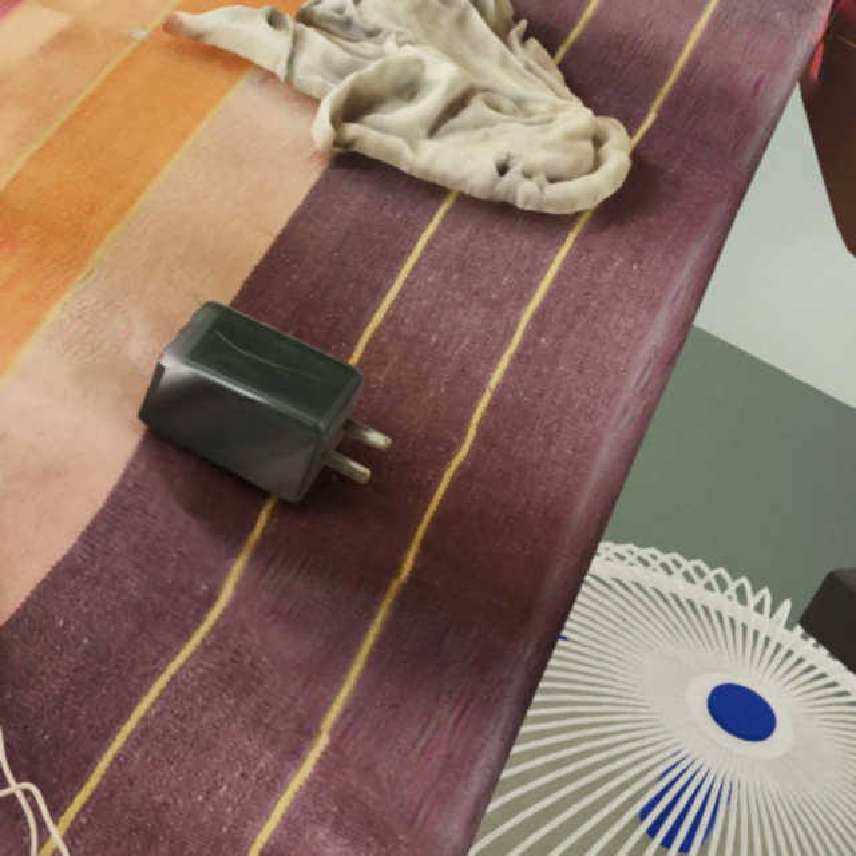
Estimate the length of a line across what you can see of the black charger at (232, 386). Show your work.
Real size ~ 6.0 cm
Opposite edges: (163, 349), (338, 443)
Size in the image = sqrt((338 - 163)**2 + (443 - 349)**2) = 199 px
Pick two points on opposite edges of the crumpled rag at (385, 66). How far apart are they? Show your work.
Real size ~ 16.3 cm
Opposite edges: (204, 13), (629, 139)
Size in the image = sqrt((629 - 204)**2 + (139 - 13)**2) = 443 px
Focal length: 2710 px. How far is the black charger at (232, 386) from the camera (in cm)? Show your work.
Depth = focal length * real size / size in the image = 2710 * 6.0 / 199 = 81.7 cm
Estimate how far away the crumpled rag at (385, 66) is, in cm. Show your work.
Depth = focal length * real size / size in the image = 2710 * 16.3 / 443 = 99.7 cm
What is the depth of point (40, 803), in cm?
63.2
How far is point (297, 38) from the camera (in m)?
0.97
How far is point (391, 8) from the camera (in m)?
1.01
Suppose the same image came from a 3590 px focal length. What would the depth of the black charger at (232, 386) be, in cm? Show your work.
Depth = focal length * real size / size in the image = 3590 * 6.0 / 199 = 108.2 cm
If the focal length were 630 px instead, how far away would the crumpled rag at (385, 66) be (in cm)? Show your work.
Depth = focal length * real size / size in the image = 630 * 16.3 / 443 = 23.2 cm
